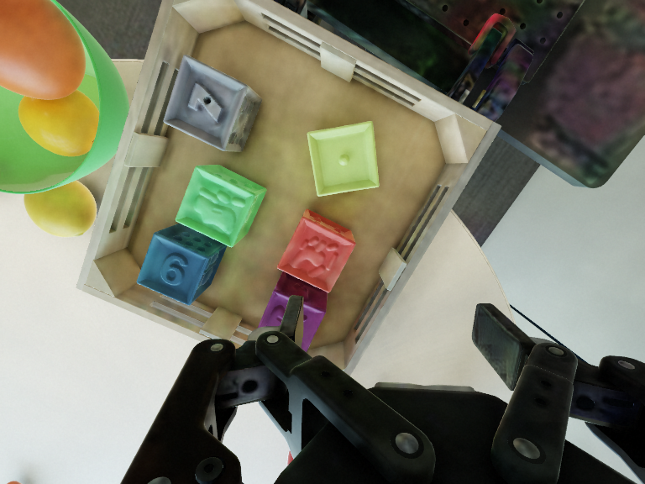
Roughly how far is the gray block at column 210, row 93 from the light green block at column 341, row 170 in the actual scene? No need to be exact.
12 centimeters

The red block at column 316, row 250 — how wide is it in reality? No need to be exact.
5 centimeters

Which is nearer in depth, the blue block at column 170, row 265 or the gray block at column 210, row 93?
the gray block

